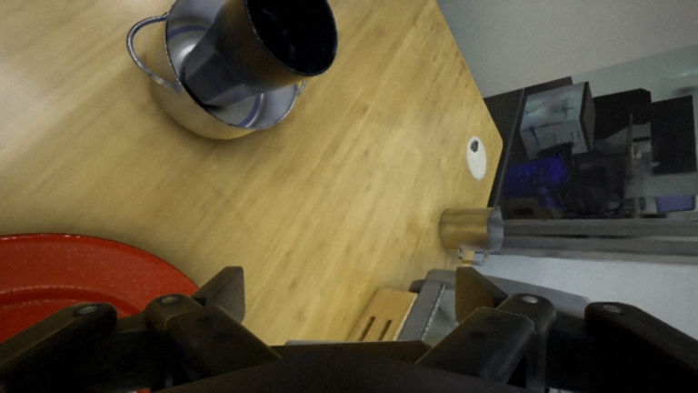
[request] Guess how far the black plastic cup at (273, 44) is from the lens. (Unit: cm) No need to be exact. Say it as you would aloud.
[reply] twenty-nine centimetres
[request] How far off is the metal pitcher at (461, 231) from whoever took this picture? (Unit: cm) No need to be exact. Say it as you would aloud.
[reply] fifty-six centimetres
[request] Compare the depth of point (506, 246) and point (499, 218). Which is farther?
[reply] point (506, 246)
